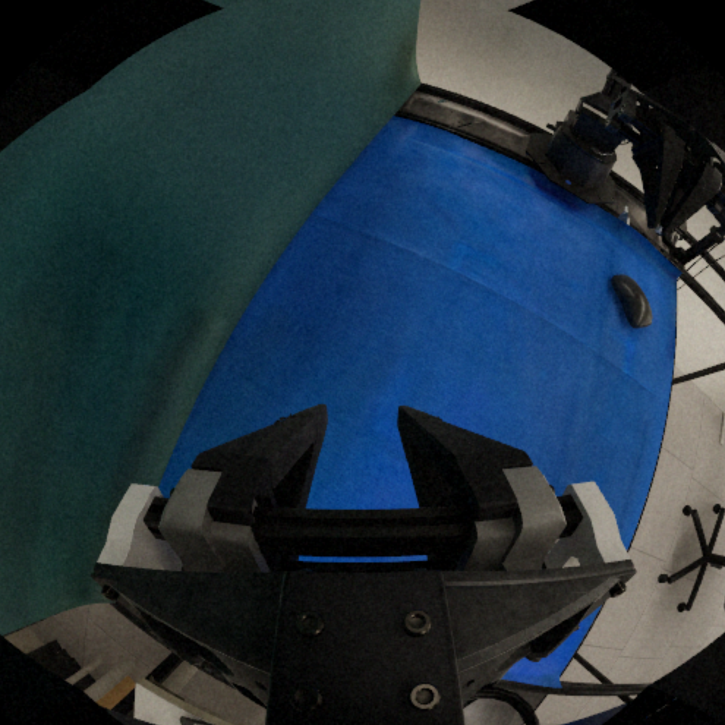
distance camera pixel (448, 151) Approximately 55 centimetres
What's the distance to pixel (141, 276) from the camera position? Approximately 27 centimetres
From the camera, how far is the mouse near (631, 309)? Approximately 43 centimetres
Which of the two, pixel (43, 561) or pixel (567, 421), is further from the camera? Pixel (567, 421)
